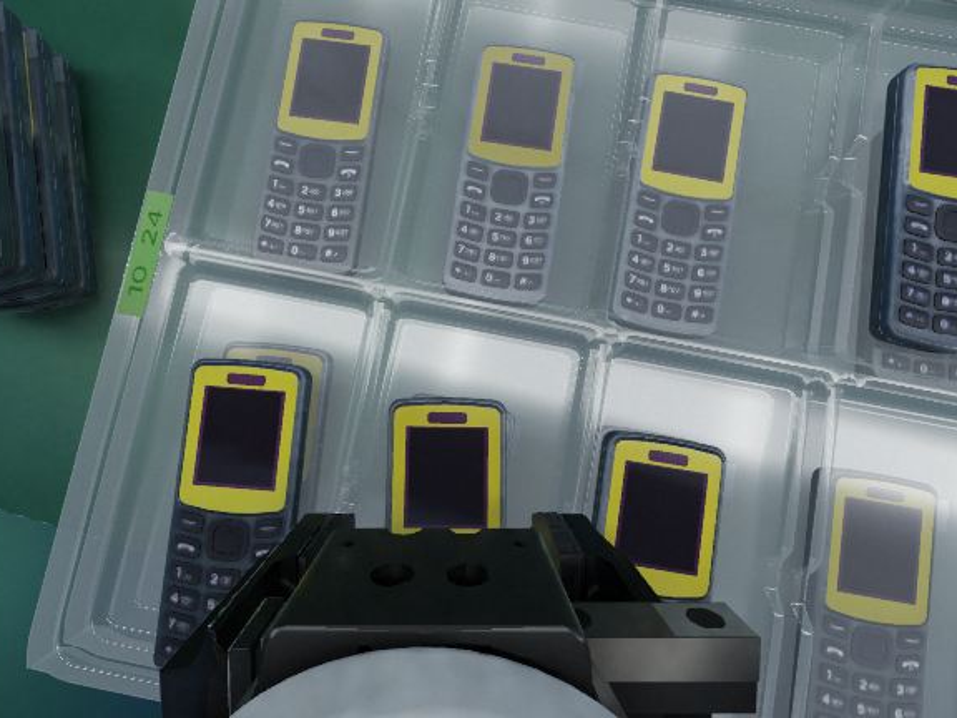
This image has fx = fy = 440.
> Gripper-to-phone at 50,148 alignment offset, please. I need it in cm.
17.6 centimetres left and 14.6 centimetres up should do it.
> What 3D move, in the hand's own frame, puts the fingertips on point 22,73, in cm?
In the end effector's own frame, reaching point 22,73 takes a move of 18.2 centimetres left, 17.5 centimetres up and 4.5 centimetres forward.
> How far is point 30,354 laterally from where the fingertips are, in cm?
That's 19.9 centimetres left.
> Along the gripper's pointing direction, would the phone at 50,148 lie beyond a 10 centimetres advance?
No
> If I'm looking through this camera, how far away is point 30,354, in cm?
Point 30,354 sits about 21.1 centimetres away.
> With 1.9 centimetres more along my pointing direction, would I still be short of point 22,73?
Yes
